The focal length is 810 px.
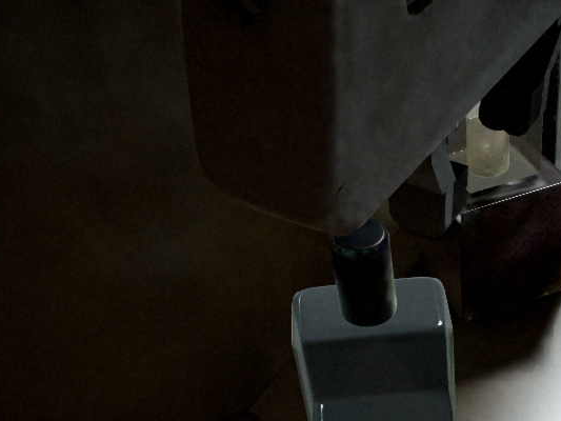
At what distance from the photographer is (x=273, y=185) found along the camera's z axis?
0.511 ft

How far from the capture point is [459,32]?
170 mm

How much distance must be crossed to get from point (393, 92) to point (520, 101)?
4.62 inches

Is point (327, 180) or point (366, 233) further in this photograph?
point (366, 233)

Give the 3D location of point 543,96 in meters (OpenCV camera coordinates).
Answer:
(0.086, -0.037, 0.263)

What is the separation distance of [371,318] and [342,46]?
6.43 inches

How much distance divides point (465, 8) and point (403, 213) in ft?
0.25

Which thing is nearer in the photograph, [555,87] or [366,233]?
[366,233]

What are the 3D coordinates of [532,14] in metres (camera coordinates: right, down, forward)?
(0.063, -0.049, 0.202)

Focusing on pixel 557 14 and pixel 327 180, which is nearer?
pixel 327 180

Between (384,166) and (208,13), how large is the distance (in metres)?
0.05

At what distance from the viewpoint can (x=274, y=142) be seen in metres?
0.15

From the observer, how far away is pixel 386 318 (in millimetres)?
285

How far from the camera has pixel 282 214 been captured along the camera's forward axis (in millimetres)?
159

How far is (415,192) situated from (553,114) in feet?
1.24

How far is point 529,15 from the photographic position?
20.1 centimetres

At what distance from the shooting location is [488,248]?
346 mm

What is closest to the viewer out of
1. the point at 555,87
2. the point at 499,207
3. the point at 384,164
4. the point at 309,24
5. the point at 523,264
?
the point at 309,24

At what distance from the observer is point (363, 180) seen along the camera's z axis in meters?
0.16

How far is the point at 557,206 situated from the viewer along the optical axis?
0.34 meters

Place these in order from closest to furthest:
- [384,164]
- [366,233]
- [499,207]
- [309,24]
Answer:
[309,24] → [384,164] → [366,233] → [499,207]

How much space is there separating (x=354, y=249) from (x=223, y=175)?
11.1 centimetres

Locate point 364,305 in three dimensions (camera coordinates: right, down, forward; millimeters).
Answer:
(29, 33, 279)
